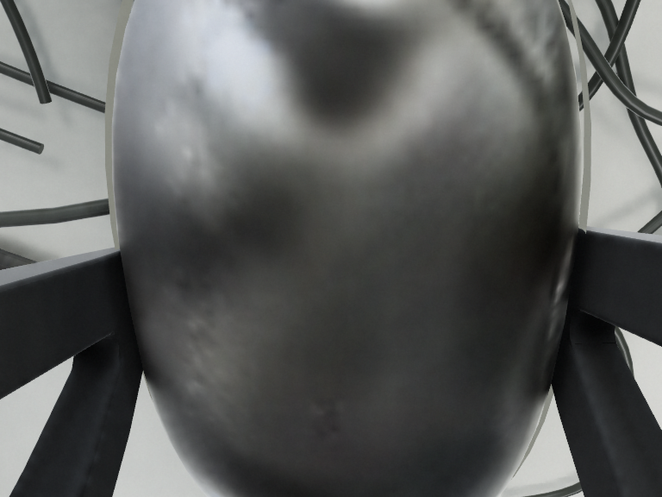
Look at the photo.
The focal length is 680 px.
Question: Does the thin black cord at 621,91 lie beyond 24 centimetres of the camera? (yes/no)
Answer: no

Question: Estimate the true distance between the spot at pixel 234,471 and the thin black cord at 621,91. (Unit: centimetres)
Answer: about 10.0 centimetres

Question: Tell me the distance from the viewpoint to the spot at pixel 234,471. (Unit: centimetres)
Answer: about 9.1 centimetres

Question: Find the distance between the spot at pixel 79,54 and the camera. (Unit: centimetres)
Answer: about 15.0 centimetres

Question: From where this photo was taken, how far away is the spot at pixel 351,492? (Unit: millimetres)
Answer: about 88 millimetres

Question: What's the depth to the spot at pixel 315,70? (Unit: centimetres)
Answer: about 6.7 centimetres

